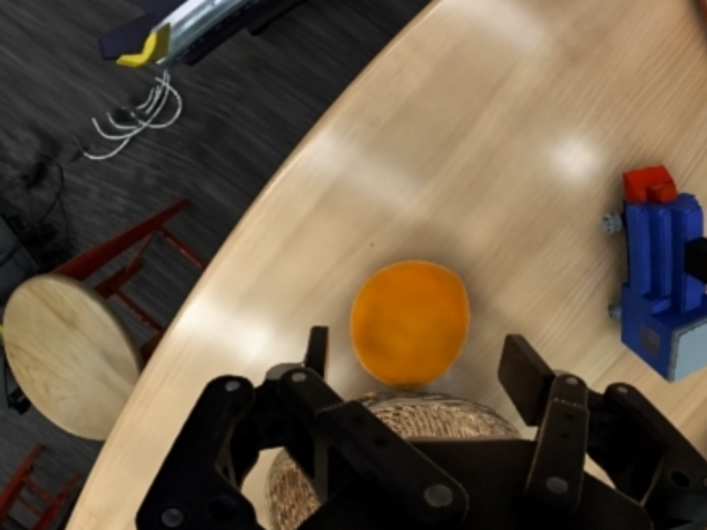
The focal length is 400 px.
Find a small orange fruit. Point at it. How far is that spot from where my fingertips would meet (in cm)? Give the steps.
Where the fingertips would meet: at (415, 340), depth ≈ 16.8 cm
Small orange fruit: at (414, 299), depth ≈ 16.2 cm
Forward = object depth - fingertip depth = 16.2 - 16.8 = -0.6 cm
Right of the fingertips ≈ -0.1 cm
Down from the fingertips ≈ -1.7 cm
Total distance = √(forward² + right² + down²) = √((-0.6)² + (-0.1)² + (-1.7)²) = 1.8 cm
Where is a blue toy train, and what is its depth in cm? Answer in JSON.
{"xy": [698, 324], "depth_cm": 15.1}
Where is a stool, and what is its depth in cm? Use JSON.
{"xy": [65, 373], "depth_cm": 58.0}
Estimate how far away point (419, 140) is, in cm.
17.8
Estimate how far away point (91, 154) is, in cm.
105.7
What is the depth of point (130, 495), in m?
0.275
